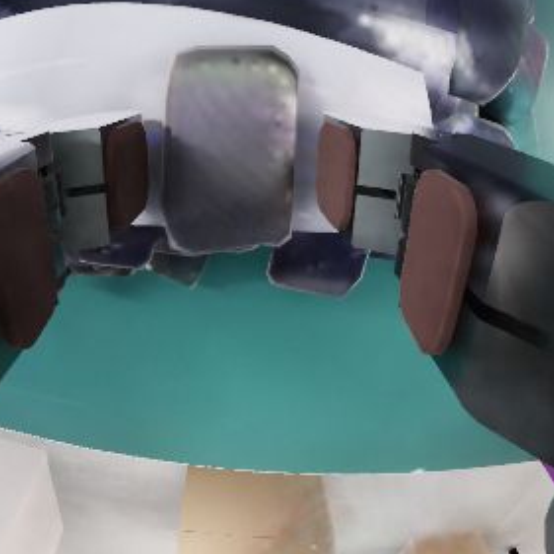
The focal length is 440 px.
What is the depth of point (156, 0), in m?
0.15
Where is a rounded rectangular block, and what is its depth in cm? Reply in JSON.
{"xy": [219, 182], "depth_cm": 14.1}
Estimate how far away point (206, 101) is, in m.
0.13
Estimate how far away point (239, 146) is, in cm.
13.8
